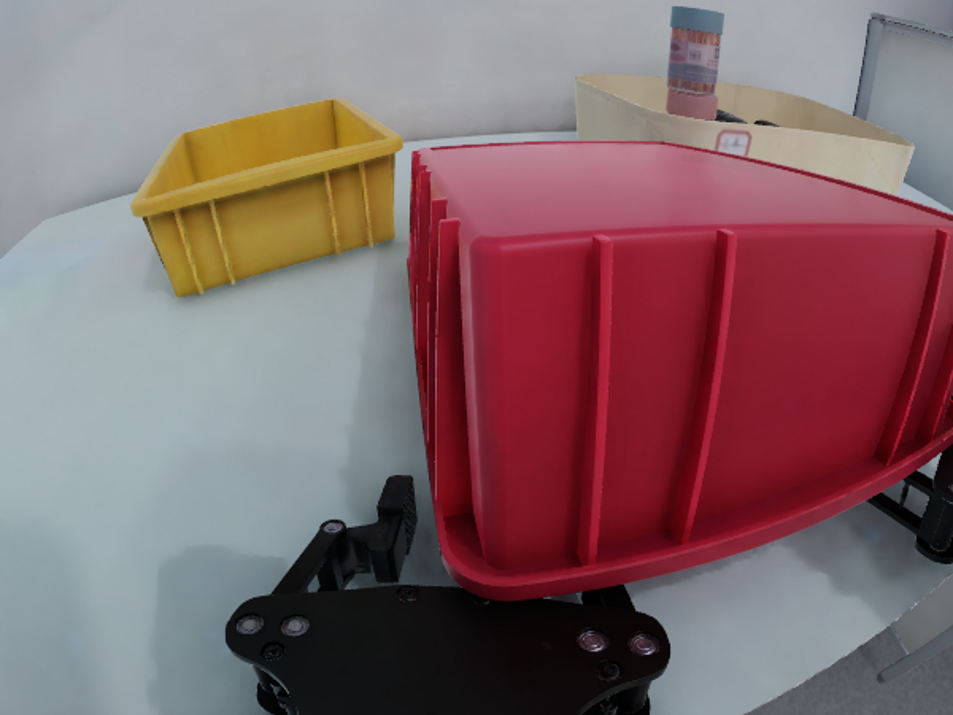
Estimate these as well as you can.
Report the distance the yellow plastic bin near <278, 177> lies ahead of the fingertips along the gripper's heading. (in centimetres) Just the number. 14.6
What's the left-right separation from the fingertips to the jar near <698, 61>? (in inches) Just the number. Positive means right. +7.2
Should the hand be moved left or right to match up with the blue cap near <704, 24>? right
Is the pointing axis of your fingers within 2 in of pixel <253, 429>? No.
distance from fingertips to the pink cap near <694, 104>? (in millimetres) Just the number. 408
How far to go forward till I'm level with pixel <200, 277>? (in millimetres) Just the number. 150
